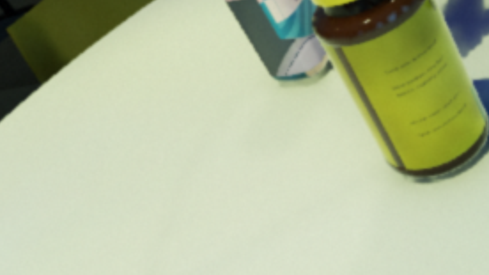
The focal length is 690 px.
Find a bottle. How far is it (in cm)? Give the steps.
Position in the image: (426, 96)
Endpoints: (354, 103), (458, 50)
Size in the image = √((458 - 354)² + (103 - 50)²) = 117 px
True size ≈ 4.7 cm
Depth = focal length × true size / size in the image = 690 × 4.7 / 117 = 27.7 cm
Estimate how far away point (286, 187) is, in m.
0.346
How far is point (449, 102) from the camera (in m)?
0.280
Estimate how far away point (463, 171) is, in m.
0.295
